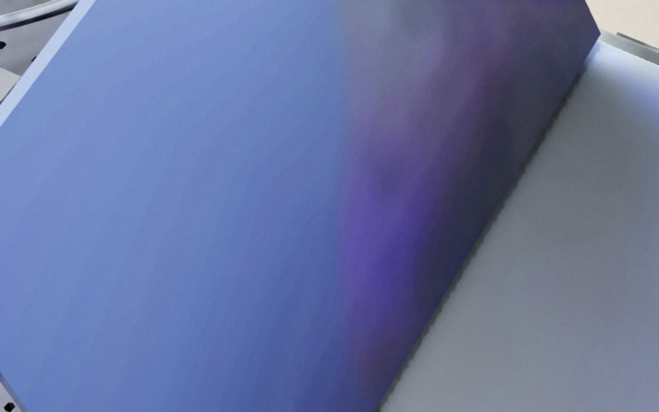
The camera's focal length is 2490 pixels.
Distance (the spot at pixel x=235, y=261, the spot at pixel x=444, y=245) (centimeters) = 15
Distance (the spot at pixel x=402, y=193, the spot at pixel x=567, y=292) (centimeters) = 10
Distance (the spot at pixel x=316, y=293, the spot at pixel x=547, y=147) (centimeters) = 18
